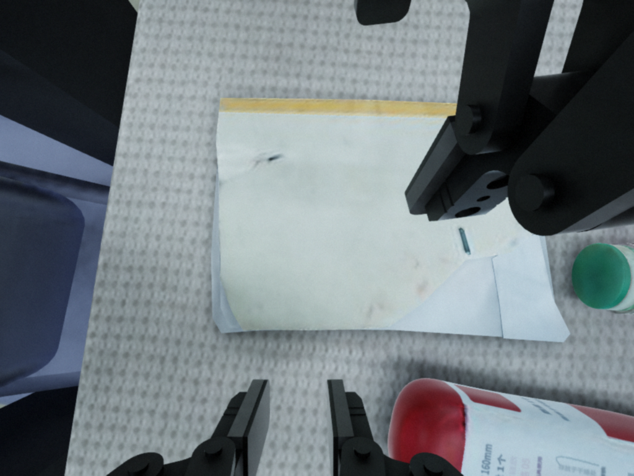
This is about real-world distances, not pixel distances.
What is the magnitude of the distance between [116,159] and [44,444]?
350mm

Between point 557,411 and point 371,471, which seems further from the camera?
point 557,411

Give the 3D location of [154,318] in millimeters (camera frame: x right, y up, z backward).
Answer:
(-102, -50, -180)

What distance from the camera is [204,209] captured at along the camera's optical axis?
7.28 inches

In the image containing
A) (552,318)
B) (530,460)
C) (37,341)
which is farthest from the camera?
(37,341)

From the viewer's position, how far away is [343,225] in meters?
0.17

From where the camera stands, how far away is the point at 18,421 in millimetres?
348

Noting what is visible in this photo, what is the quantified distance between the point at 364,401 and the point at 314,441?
3.9cm

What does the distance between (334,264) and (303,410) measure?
92 mm

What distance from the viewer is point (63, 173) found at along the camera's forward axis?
0.55 meters

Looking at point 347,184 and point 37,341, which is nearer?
point 347,184

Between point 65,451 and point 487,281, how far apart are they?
0.45 meters

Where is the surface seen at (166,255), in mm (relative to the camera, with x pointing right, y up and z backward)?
(-96, -11, -183)

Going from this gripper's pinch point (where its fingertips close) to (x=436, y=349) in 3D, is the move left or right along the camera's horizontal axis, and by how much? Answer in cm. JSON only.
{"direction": "right", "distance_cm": 8.3}

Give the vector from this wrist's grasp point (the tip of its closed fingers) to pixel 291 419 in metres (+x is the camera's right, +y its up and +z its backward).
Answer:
(-0.007, -0.038, -0.053)

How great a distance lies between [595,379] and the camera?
0.18m

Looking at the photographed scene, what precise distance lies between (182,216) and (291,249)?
75mm

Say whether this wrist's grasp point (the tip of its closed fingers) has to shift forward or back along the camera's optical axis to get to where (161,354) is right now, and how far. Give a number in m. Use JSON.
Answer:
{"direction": "forward", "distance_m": 0.057}

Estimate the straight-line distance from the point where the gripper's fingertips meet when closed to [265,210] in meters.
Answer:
0.11

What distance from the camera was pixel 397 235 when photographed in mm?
173

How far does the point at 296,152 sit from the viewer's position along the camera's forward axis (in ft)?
0.58

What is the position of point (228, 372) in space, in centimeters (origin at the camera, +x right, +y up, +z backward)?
(-5.5, -8.3, -17.7)

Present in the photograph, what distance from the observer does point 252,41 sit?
0.19 m

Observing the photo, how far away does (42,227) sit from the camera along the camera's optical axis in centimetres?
28.4

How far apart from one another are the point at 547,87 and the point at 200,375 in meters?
0.20

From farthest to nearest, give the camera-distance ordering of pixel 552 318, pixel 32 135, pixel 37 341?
1. pixel 32 135
2. pixel 37 341
3. pixel 552 318
